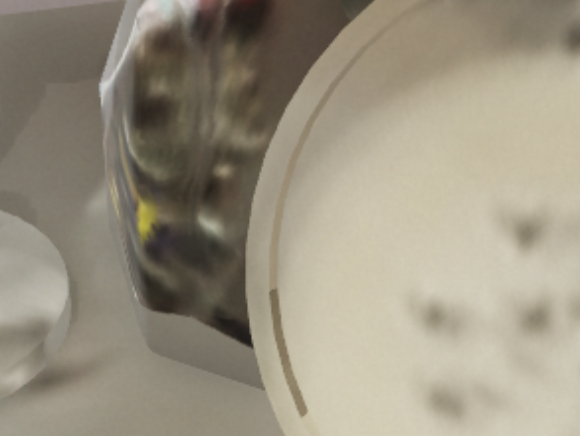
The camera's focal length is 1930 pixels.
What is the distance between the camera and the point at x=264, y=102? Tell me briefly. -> Looks like 0.532 metres.
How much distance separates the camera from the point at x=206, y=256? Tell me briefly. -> The camera is 0.528 metres from the point at x=206, y=256.
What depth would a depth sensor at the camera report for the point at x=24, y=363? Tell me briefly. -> I'd say 0.545 metres.
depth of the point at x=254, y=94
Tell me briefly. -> About 0.531 metres from the camera.
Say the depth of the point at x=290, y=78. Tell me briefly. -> Looks like 0.538 metres.
